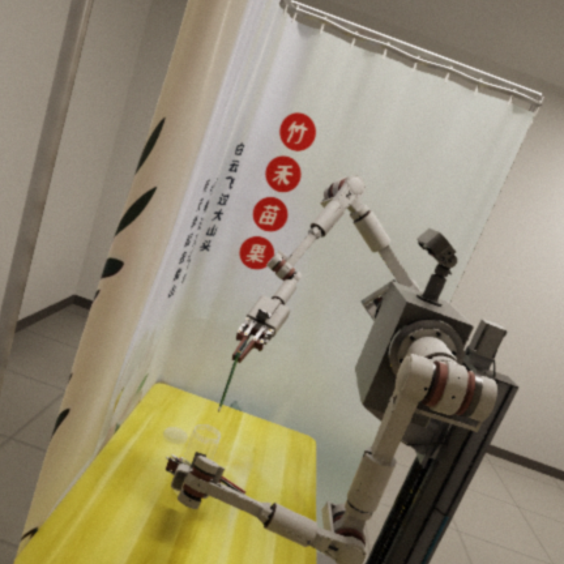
viewer distance to the spot at (13, 473): 229cm
viewer distance to the spot at (423, 515): 143cm
the spot at (415, 430) depth estimate: 139cm
the spot at (217, 495) vs the spot at (48, 154) farther: The spot at (217, 495)
the spot at (413, 507) distance from viewpoint: 143cm
